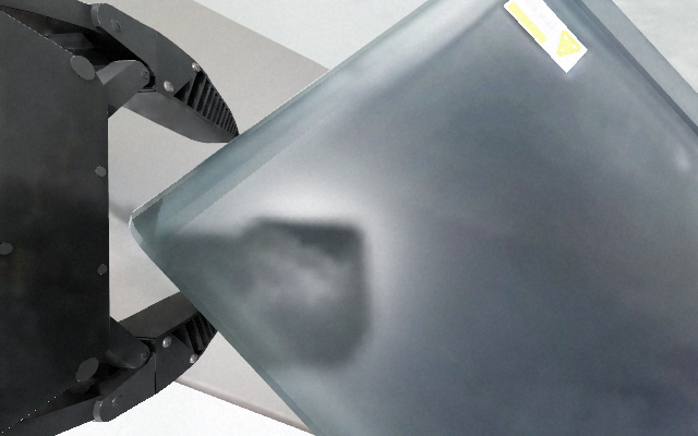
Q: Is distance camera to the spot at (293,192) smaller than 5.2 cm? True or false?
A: false
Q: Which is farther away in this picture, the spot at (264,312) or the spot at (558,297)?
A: the spot at (558,297)
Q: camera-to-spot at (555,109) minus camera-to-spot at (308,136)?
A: 2.6 cm
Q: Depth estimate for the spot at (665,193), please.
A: 13.4 cm
